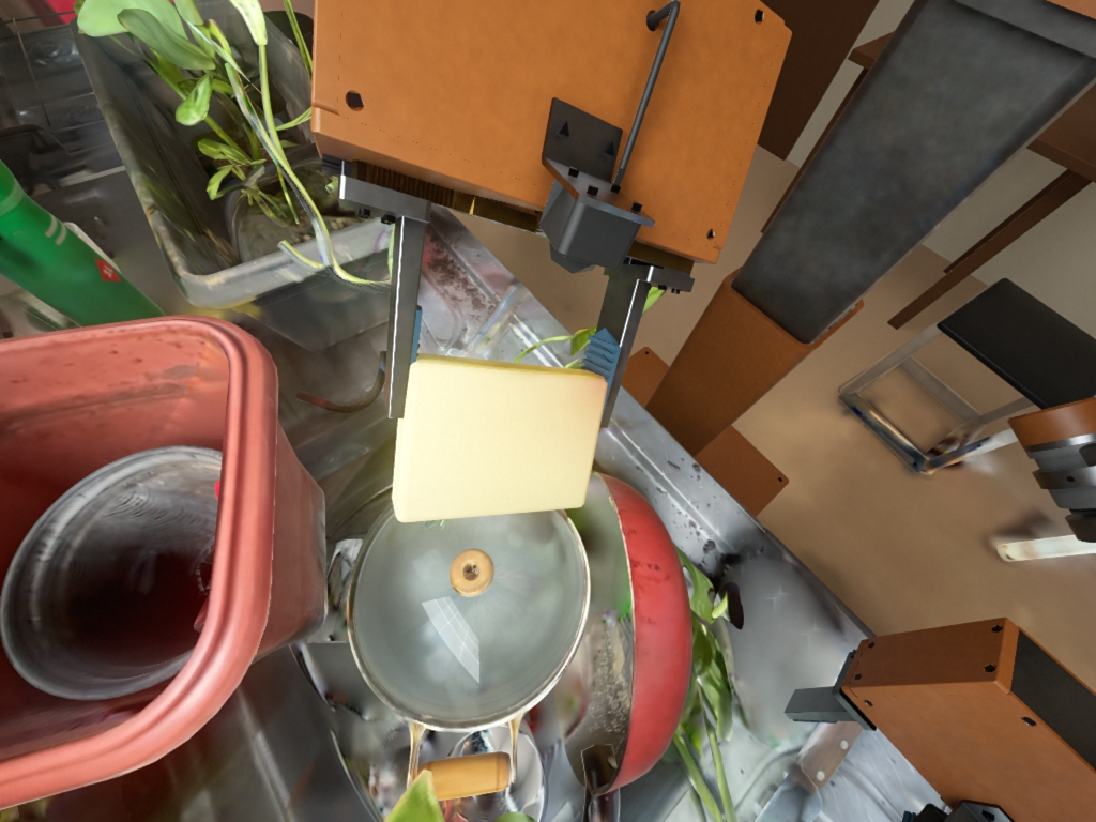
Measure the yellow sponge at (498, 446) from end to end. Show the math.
Actual span ≈ 9.1 cm
Endpoints: (397, 436), (593, 456)
Span in pixels = √((593 - 397)² + (456 - 436)²) = 197 px
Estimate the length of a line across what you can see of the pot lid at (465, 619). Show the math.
Actual span ≈ 21.4 cm
Endpoints: (346, 616), (586, 623)
Span in pixels = √((586 - 346)² + (623 - 616)²) = 240 px
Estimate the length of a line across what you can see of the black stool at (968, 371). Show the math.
Actual span ≈ 39.6 cm
Endpoints: (936, 323), (1015, 441)
Span in pixels = √((1015 - 936)² + (441 - 323)²) = 142 px
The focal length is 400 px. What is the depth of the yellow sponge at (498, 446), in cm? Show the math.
Distance from the camera = focal length · actual span / span in pixels = 400 · 9.1 / 197 = 18.5 cm
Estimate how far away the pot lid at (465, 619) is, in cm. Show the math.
Distance from the camera = focal length · actual span / span in pixels = 400 · 21.4 / 240 = 35.7 cm
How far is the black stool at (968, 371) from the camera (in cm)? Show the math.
Distance from the camera = focal length · actual span / span in pixels = 400 · 39.6 / 142 = 111.5 cm
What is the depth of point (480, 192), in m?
0.136
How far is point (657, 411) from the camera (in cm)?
78.7
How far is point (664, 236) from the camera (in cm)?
16.2
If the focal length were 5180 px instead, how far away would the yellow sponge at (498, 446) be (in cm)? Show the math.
Distance from the camera = focal length · actual span / span in pixels = 5180 · 9.1 / 197 = 239.3 cm
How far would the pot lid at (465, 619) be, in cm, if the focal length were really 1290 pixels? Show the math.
Distance from the camera = focal length · actual span / span in pixels = 1290 · 21.4 / 240 = 115.0 cm
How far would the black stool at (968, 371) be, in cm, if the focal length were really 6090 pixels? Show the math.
Distance from the camera = focal length · actual span / span in pixels = 6090 · 39.6 / 142 = 1698.3 cm
